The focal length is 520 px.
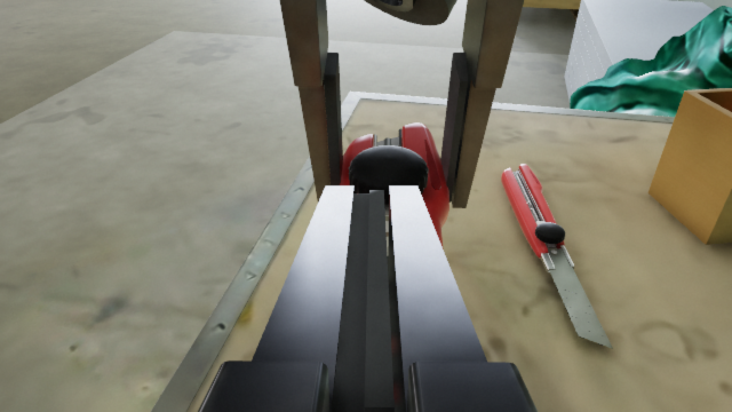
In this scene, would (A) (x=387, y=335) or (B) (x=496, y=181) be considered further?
(B) (x=496, y=181)

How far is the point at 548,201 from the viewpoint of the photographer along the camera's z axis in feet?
1.537

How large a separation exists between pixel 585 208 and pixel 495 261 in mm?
119

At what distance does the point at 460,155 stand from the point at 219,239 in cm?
155.7

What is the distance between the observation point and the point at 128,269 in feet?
4.922

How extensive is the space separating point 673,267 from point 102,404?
1.158 meters

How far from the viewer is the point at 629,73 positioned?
3.855ft

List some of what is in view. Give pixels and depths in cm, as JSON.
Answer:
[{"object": "red utility knife", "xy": [524, 184], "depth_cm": 48.0}]

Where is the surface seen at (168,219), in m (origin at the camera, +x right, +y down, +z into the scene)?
(-0.652, 0.043, 1.711)

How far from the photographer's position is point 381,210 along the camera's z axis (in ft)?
0.212

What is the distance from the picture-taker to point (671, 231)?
1.415 ft

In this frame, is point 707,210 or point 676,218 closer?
point 707,210

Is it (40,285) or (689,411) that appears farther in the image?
(40,285)

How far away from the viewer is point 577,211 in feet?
1.497

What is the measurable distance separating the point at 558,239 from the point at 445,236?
0.087m

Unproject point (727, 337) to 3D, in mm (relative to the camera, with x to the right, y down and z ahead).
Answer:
(235, 85, 336)

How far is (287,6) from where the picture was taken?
11.3cm

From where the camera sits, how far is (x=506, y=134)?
58.4 cm
